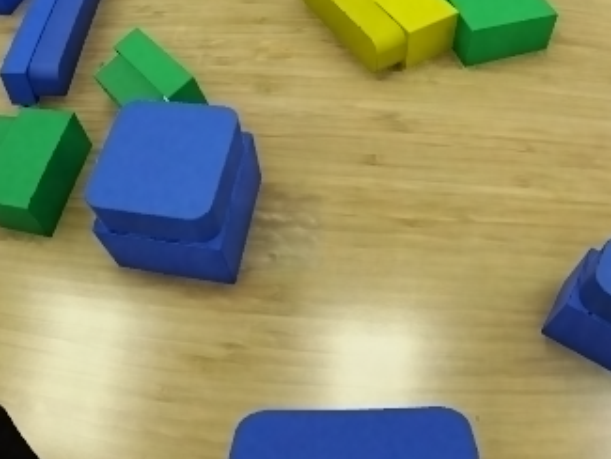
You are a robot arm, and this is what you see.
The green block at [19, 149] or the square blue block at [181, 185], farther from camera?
the green block
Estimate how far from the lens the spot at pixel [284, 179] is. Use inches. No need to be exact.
approximately 12 in
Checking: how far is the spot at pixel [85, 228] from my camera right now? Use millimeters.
approximately 297 mm
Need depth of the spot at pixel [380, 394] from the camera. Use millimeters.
approximately 246 mm
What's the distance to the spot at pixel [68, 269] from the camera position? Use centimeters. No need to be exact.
approximately 28 cm
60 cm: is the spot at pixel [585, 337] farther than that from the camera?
no
